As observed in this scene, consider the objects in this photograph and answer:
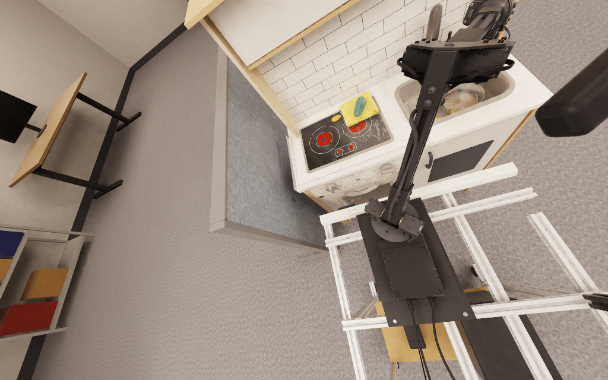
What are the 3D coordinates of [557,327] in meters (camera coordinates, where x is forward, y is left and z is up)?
(0.726, -0.939, -0.509)

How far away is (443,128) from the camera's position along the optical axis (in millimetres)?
519

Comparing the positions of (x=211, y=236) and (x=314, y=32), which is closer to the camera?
(x=314, y=32)

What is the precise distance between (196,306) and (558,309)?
70.41 inches

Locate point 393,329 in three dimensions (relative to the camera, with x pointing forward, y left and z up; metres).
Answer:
(0.855, -0.392, -0.610)

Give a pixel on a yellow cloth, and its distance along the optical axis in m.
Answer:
(348, 112), 0.653 m

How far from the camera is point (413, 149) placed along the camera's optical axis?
0.28 metres

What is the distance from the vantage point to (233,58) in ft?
1.47

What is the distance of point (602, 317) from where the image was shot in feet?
1.07

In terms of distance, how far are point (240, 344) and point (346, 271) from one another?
0.81m

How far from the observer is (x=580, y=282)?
1.141 ft

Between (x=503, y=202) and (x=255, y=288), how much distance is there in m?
1.32

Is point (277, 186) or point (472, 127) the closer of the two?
point (472, 127)

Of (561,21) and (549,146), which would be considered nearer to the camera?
(549,146)

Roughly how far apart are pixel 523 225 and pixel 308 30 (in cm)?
115.7

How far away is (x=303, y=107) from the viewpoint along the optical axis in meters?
0.69

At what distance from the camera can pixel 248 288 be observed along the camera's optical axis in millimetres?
1322

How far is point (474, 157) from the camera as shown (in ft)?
2.14
